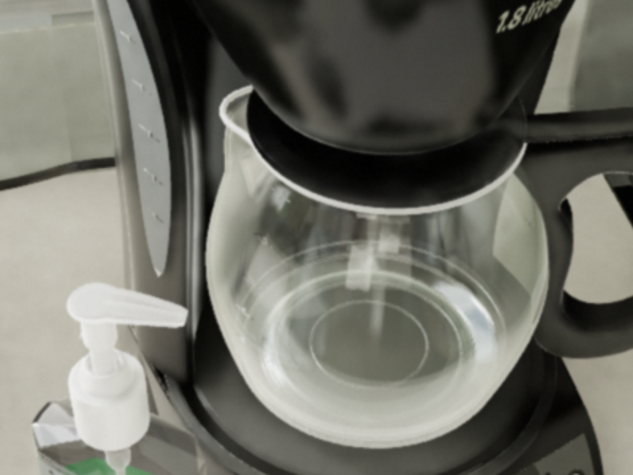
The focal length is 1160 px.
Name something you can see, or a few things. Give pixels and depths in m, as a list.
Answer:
- glass coffee carafe (335, 318): 0.454 m

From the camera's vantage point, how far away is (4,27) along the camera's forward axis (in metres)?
0.68

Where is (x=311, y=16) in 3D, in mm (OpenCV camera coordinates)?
(-2, -69, 366)

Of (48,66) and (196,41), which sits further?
(48,66)

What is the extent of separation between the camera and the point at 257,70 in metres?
0.41

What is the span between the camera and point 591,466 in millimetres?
541

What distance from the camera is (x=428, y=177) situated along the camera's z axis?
437 mm

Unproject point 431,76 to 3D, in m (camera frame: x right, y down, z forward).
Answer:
(0.037, -0.052, 0.381)

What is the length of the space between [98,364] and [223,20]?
0.429ft

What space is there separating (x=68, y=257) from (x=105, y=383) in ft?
0.88

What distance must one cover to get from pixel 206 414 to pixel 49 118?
26.7 centimetres

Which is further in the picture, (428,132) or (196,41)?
(196,41)

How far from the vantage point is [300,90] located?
0.40 metres

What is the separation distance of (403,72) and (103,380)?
154 millimetres

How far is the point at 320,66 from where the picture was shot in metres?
0.38

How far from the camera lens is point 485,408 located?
0.54m

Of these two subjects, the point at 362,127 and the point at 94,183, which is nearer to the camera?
the point at 362,127

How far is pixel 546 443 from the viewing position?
21.00 inches
